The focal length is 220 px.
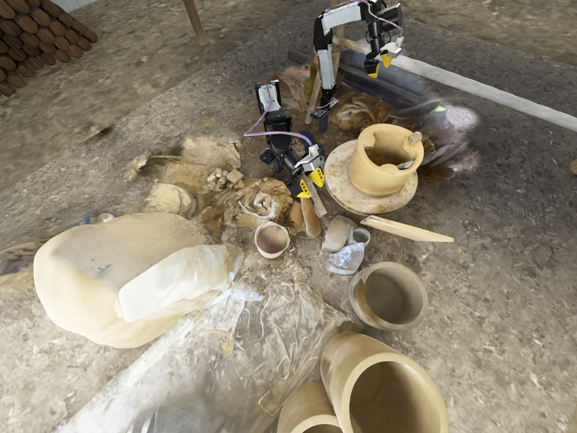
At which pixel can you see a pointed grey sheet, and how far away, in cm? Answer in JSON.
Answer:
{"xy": [437, 159], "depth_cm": 122.9}

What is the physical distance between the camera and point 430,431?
0.575 m

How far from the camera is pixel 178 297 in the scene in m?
0.818

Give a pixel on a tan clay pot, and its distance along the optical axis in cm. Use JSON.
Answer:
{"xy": [364, 167], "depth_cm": 93.1}

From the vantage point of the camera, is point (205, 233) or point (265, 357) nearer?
point (265, 357)

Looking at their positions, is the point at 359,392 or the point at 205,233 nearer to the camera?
the point at 359,392

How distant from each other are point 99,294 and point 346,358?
810mm

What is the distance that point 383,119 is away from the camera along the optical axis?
4.828 feet

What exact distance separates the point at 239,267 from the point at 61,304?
61.7 centimetres

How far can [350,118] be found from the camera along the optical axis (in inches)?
60.35

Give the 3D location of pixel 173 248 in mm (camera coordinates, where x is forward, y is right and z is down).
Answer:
(907, -477, 132)

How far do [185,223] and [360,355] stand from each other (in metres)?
0.887

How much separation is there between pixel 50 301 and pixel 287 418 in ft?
2.673

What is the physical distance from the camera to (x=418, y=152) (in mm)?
920

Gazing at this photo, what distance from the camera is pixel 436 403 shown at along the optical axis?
1.883 feet

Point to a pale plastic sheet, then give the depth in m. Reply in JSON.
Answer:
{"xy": [187, 274], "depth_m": 0.834}

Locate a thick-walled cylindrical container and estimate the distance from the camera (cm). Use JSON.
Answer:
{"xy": [386, 295], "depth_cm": 101.1}

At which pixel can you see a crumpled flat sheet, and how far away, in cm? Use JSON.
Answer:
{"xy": [274, 346], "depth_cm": 99.0}

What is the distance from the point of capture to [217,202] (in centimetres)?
126.8

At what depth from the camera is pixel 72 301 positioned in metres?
0.669

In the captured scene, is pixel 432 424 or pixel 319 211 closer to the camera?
pixel 432 424

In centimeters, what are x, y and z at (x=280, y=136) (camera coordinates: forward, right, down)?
(60.0, -2.2, -21.8)
